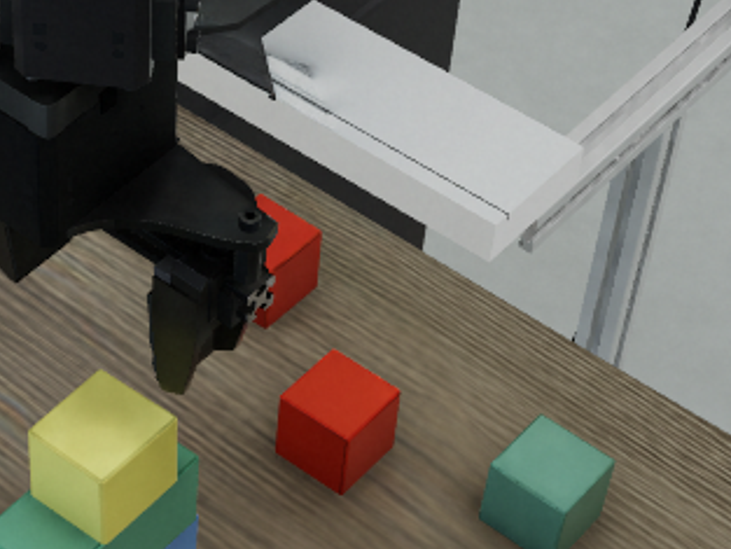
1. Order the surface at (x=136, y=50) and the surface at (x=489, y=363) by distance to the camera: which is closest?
surface at (x=136, y=50)
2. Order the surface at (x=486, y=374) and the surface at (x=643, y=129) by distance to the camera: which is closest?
surface at (x=486, y=374)
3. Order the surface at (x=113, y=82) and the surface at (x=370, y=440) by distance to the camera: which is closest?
surface at (x=113, y=82)
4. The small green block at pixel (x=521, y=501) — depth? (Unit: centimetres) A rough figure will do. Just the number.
71
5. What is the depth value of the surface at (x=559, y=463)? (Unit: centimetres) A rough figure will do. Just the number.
71
